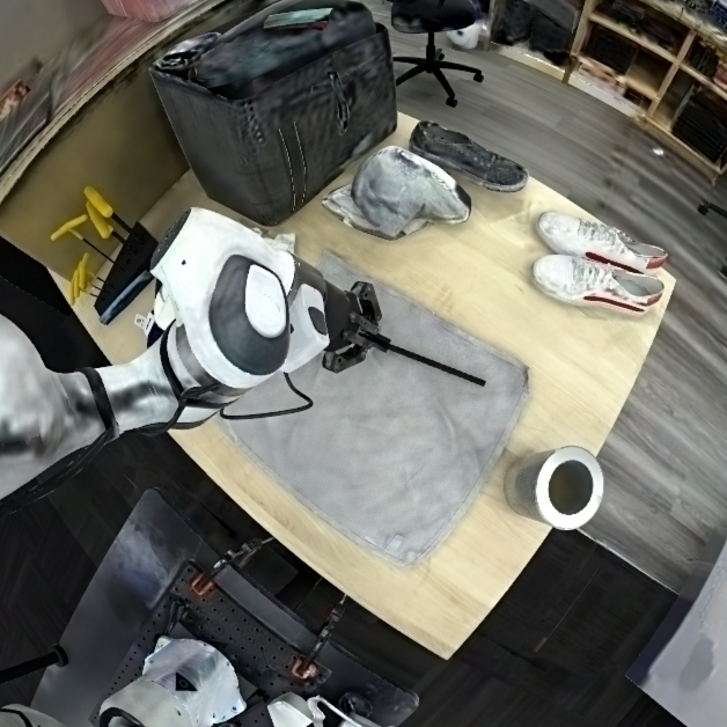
distance from camera to the dark fabric bin at (292, 111) in centimeters? Roughly is fine. Answer in JSON.
Answer: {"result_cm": 48}
Of the two, the silver metal cylinder at (572, 470) and the point at (581, 680), which is closest to the camera? Answer in JSON.
Answer: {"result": "silver metal cylinder at (572, 470)"}
I'd like the distance from the camera to the point at (463, 125). Answer in centimeters. Roughly is fine. Answer in JSON.
Answer: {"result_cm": 182}
Compare the depth of the point at (212, 714) and the point at (396, 142); which is closer to the camera? Answer in JSON.
Answer: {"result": "point at (212, 714)"}
Check whether the distance from the camera to the point at (301, 630) exceeds 30 centimetres. Answer in JSON.
Answer: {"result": true}
The silver metal cylinder at (572, 470) is how far from the dark fabric bin at (292, 111) in centimeters? Roughly is fine. Answer in JSON.
Answer: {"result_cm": 62}
